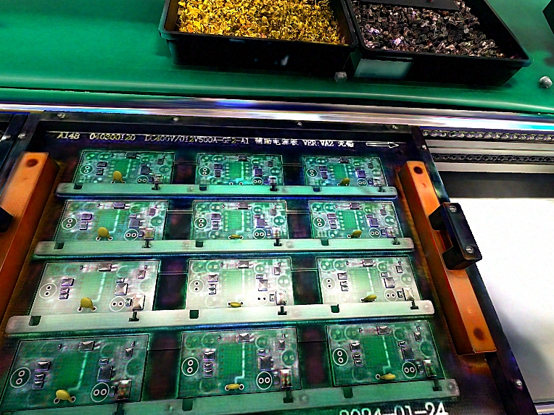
What is the depth value of the spot at pixel [465, 385]? Use m.

It's roughly 0.179 meters from the lens.

What is the depth value of the green circuit board at [270, 347]? Use m.

It's roughly 0.178 meters from the lens.

What is the depth value of the black carrier at [25, 182]? Use m.

It's roughly 0.198 meters from the lens.

What is the depth value of the spot at pixel [133, 11]? Use m.

It's roughly 0.329 meters from the lens.

What is the depth value of the spot at pixel [352, 331]? Use m.

It's roughly 0.187 meters from the lens.

